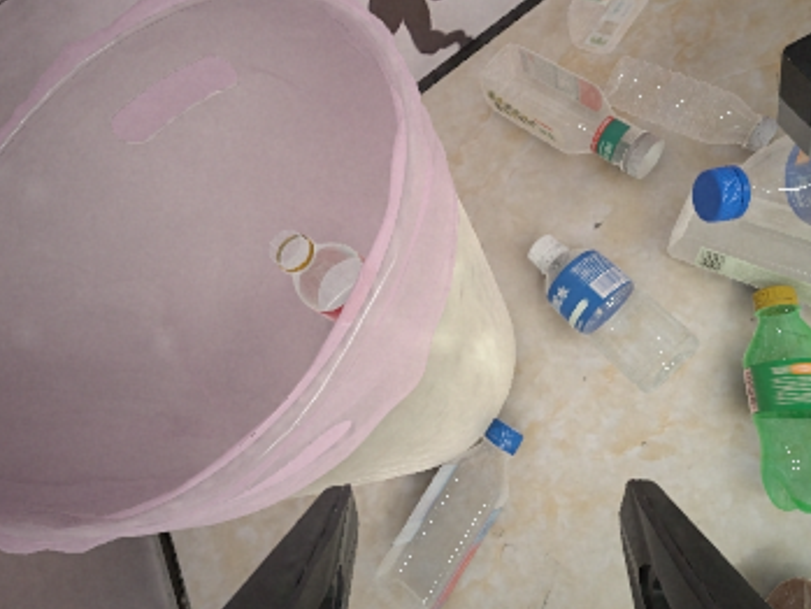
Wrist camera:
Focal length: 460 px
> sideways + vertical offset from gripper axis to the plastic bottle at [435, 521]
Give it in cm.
Left by 3.3 centimeters, then down by 24.2 centimeters.
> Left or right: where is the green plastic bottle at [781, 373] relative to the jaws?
Right.
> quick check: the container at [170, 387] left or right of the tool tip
Left.
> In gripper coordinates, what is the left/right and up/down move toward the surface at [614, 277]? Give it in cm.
Right by 11.0 centimeters, then down by 9.0 centimeters.
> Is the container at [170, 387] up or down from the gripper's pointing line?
Down.
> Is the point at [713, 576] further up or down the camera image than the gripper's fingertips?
Down.
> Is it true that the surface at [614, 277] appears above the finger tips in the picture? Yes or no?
Yes.
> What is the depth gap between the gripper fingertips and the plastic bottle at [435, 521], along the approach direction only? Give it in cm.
~15.9 centimeters.
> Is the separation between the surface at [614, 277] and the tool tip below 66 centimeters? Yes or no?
Yes.
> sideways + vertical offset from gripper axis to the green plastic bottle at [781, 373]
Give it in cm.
Right by 21.1 centimeters, then down by 12.3 centimeters.
